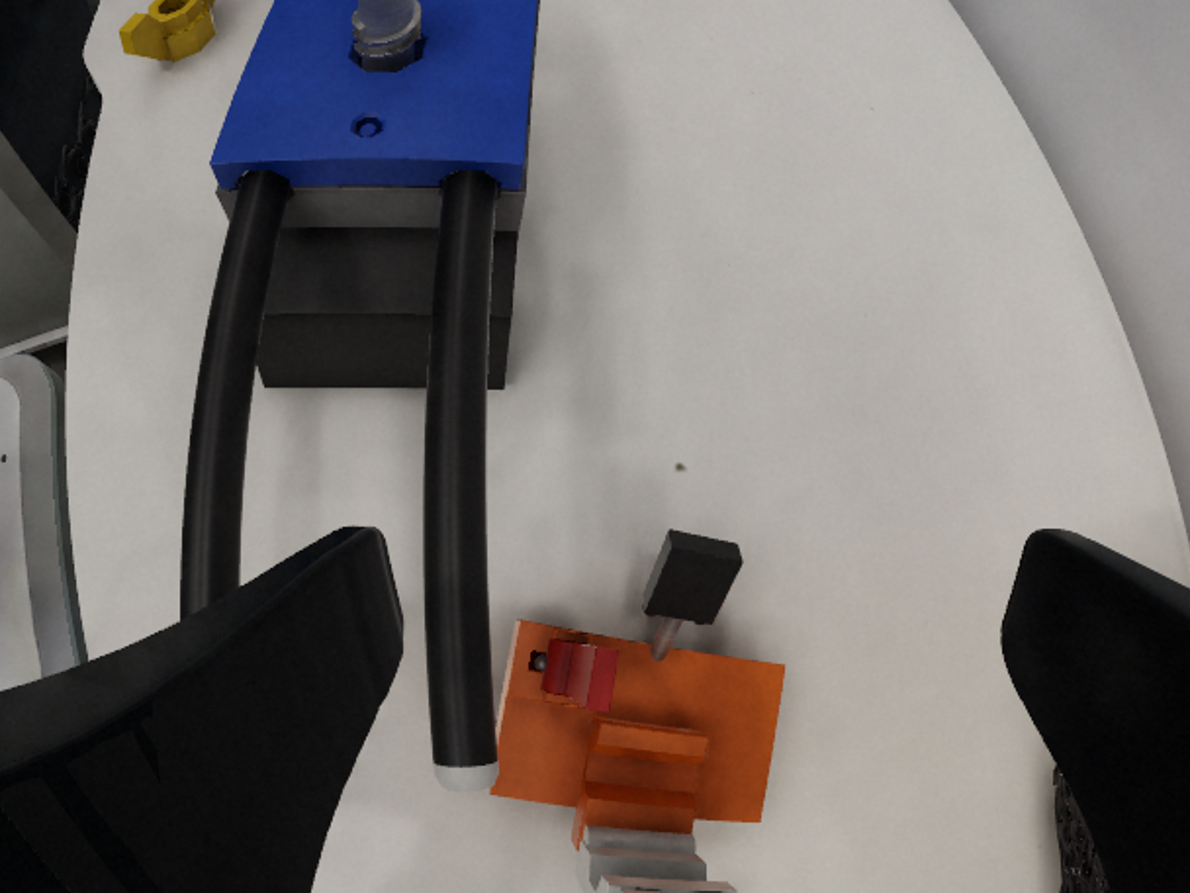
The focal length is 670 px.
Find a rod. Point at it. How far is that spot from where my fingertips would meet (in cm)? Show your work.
Where the fingertips would meet: at (717, 587), depth ≈ 9.3 cm
Rod: at (464, 594), depth ≈ 13.9 cm
Forward = object depth - fingertip depth = 13.9 - 9.3 = 4.6 cm
Right of the fingertips ≈ -5.1 cm
Down from the fingertips ≈ 1.1 cm
Straight-line distance = sqrt(forward^2 + right^2 + down^2) = sqrt(4.6^2 + (-5.1)^2 + 1.1^2) = 7.0 cm
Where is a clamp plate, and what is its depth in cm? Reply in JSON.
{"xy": [320, 108], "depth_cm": 14.8}
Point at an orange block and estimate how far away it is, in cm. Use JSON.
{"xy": [640, 721], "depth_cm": 20.5}
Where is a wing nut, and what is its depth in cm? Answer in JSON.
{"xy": [147, 36], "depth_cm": 19.8}
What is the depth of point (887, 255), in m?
0.314
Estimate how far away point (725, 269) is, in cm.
28.2
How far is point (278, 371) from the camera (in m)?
0.208
